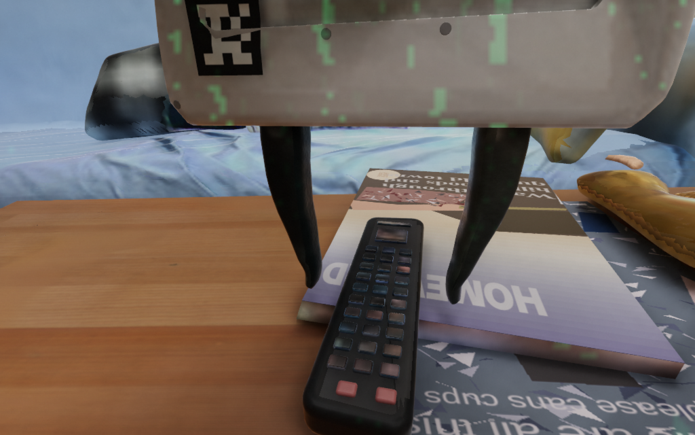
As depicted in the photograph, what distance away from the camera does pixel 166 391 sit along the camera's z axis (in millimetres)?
178

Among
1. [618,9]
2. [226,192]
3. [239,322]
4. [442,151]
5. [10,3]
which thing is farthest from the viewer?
[10,3]

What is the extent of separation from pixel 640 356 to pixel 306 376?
0.168 m

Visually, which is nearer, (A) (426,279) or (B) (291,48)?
(B) (291,48)

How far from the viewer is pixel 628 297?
0.209 metres

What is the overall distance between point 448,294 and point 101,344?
0.681 ft

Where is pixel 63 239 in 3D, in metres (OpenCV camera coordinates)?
(-0.271, 0.021, 0.329)

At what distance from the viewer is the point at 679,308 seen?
21.5 centimetres

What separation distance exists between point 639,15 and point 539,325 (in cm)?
14.8

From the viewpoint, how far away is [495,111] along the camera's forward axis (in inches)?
5.21

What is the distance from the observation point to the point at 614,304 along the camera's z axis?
204 millimetres

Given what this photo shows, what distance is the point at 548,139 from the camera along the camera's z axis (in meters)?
0.588

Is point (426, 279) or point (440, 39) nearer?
point (440, 39)

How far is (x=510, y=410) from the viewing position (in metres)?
0.159

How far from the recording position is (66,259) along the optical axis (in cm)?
29.7

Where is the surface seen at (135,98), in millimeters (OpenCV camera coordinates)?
(-519, -291, 844)

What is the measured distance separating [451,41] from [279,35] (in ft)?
0.218
